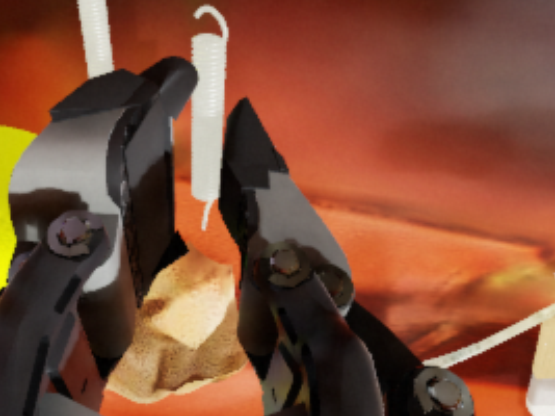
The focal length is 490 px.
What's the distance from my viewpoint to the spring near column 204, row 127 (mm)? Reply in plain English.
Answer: Looking through the camera, the spring near column 204, row 127 is about 123 mm away.
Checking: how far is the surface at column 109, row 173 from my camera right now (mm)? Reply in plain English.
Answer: The surface at column 109, row 173 lies at roughly 81 mm from the camera.
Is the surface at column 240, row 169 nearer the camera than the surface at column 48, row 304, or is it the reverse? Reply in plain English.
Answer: The surface at column 240, row 169 and the surface at column 48, row 304 differ in depth, and the closer of them is the surface at column 48, row 304.
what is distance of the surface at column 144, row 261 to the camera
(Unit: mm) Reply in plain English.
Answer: The surface at column 144, row 261 appears at a camera distance of 115 mm.
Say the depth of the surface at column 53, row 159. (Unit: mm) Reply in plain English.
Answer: The depth of the surface at column 53, row 159 is 79 mm.
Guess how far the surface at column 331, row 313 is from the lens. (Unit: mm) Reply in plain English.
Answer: Relative to the camera, the surface at column 331, row 313 sits at a depth of 81 mm.
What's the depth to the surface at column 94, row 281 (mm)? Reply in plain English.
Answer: In this image, the depth of the surface at column 94, row 281 is roughly 81 mm.
